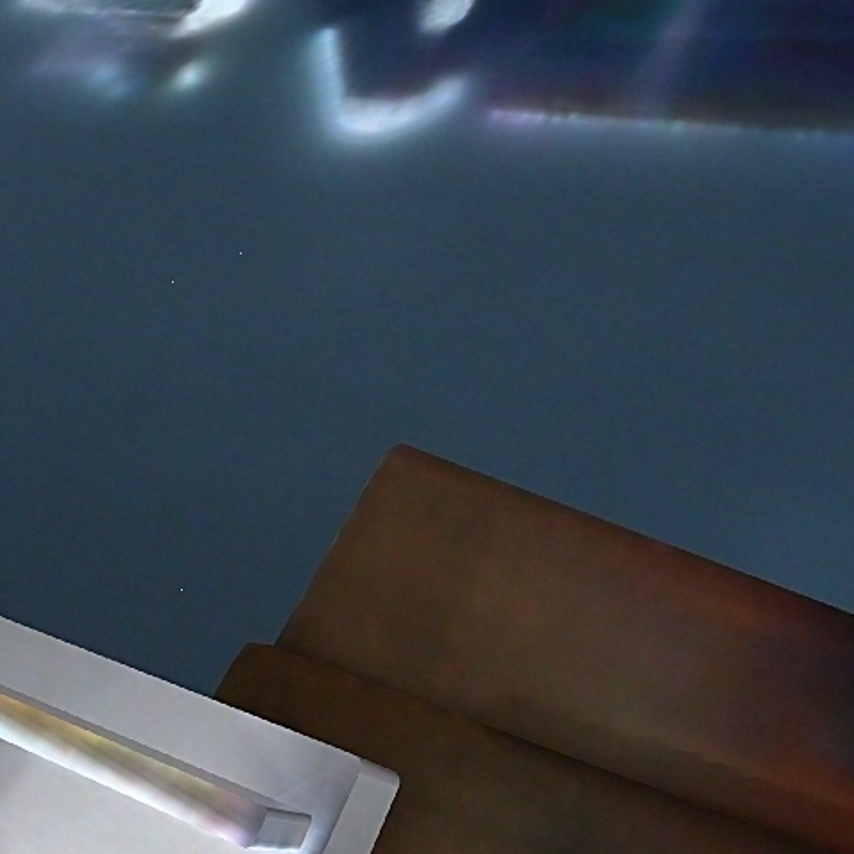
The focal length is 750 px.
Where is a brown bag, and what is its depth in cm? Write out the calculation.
Location: (765, 686)
Opposite edges: (694, 802), (775, 585)
Apparent size = √((775 − 694)² + (802 − 585)²) = 232 px
Physical size ≈ 9.6 cm
Depth = focal length × physical size / apparent size = 750 × 9.6 / 232 = 31.0 cm
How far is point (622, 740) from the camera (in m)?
0.29
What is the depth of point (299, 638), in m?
0.35
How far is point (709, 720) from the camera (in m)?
0.29
